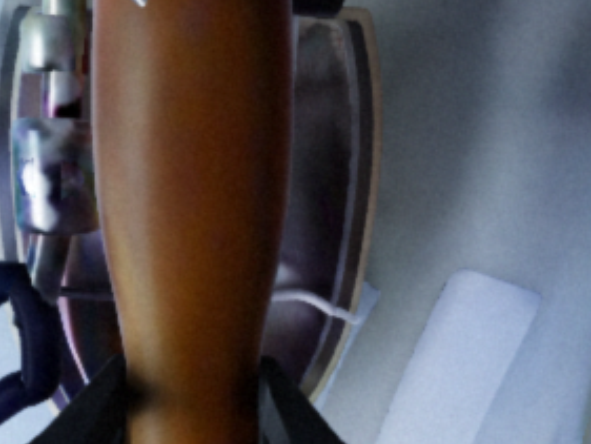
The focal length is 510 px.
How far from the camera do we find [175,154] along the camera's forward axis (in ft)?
0.245

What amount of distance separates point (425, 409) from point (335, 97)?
17.6cm

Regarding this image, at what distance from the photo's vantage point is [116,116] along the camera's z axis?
73 millimetres

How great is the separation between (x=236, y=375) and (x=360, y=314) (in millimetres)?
164

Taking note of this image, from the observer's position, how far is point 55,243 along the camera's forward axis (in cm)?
11.8

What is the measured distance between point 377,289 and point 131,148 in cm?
18.6

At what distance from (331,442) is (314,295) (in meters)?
0.094

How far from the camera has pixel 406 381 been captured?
26.0 cm

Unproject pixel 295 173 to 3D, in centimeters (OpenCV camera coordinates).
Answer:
(-0.1, -1.4, 15.7)

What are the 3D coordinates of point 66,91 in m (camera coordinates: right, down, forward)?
(-0.053, -0.030, 0.114)

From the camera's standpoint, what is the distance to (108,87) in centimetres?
7.2

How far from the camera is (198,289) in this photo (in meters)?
0.084

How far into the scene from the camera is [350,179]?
0.169 metres

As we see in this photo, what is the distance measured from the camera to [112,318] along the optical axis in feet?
0.493

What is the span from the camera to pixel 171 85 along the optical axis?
7.1 cm

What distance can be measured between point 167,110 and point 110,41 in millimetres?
12

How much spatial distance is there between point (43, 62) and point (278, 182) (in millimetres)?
67

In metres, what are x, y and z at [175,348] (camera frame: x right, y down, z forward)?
(-0.021, 0.022, 0.085)
